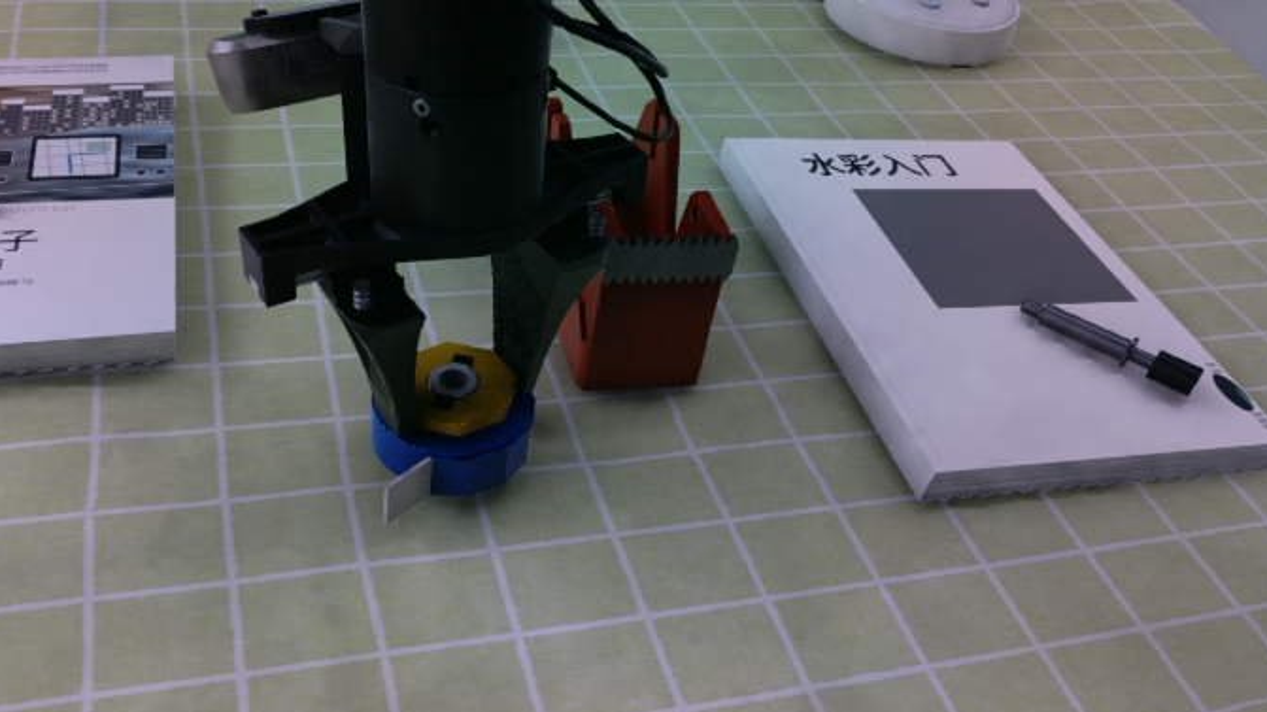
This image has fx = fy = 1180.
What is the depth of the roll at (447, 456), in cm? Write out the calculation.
True size ≈ 5.6 cm
Endpoints: (379, 459), (526, 454)
Size in the image = √((526 − 379)² + (459 − 454)²) = 147 px
Depth = focal length × true size ÷ size in the image = 1180 × 5.6 ÷ 147 = 45.0 cm
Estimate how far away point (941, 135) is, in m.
0.735
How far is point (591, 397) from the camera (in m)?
0.513
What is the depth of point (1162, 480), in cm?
52.0
